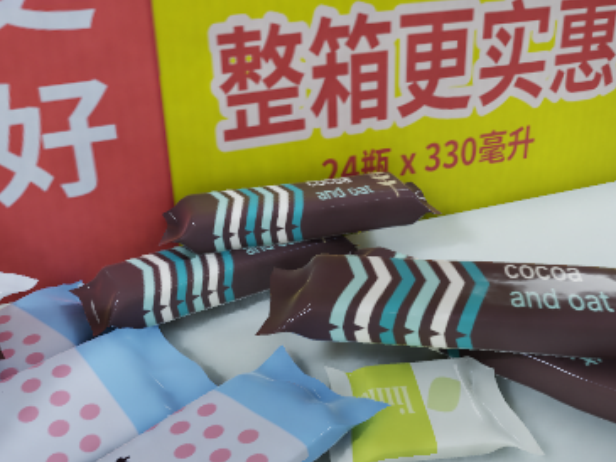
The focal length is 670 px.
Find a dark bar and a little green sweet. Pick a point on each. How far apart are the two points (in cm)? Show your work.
Dark bar: at (230, 225), depth: about 26.0 cm
Little green sweet: at (451, 403), depth: about 20.2 cm
Gap across the image: about 8.6 cm
Depth gap = 26.0 - 20.2 = 5.8 cm
Total distance = sqrt(gap across the image^2 + depth gap^2) = sqrt(8.6^2 + 5.8^2) = 10.4 cm
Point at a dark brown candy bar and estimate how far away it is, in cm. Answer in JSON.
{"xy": [421, 304], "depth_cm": 21.0}
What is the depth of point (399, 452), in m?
0.188
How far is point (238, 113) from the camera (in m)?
0.277
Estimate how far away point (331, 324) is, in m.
0.214
